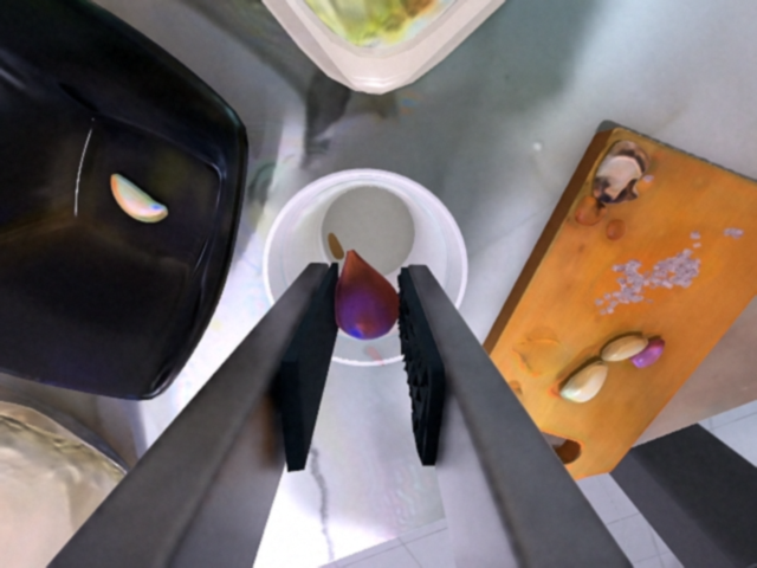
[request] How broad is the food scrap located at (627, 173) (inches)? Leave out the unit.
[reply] 0.8
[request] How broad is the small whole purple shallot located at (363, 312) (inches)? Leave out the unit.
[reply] 0.8
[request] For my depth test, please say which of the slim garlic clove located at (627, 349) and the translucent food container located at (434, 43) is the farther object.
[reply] slim garlic clove
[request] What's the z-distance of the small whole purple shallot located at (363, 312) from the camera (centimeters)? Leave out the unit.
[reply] 8.2
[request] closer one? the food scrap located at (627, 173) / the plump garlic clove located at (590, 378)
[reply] food scrap
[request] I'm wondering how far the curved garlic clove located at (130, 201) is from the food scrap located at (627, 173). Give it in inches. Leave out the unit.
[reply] 10.0
